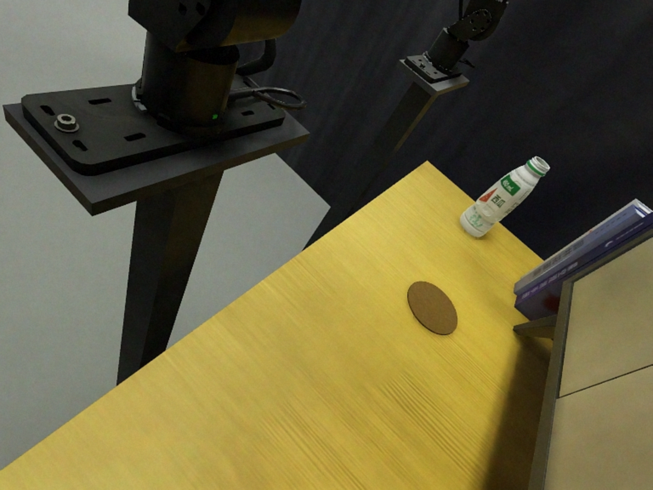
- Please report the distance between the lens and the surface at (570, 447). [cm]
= 33
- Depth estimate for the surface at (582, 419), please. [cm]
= 34
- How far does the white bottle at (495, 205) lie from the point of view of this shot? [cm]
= 74
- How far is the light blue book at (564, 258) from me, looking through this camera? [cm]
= 65
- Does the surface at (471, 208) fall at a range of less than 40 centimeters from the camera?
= no
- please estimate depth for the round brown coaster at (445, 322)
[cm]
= 58
